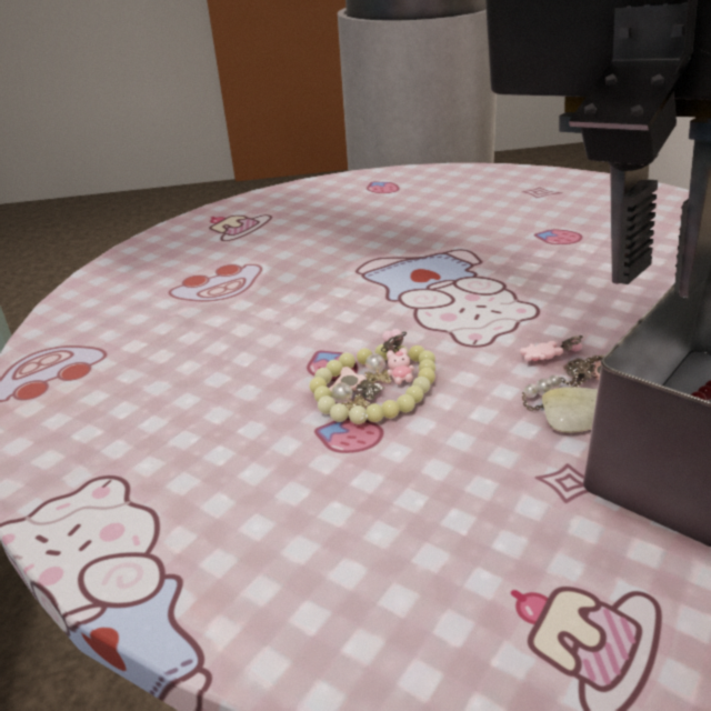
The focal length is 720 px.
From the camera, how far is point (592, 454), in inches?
12.5 inches.
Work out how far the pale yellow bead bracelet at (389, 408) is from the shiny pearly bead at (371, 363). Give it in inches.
1.7 inches.
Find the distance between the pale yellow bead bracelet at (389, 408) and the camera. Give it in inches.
14.8 inches.
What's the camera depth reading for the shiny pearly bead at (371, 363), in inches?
16.2 inches.
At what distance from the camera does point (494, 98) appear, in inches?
32.2 inches.
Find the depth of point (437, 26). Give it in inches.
28.5 inches.
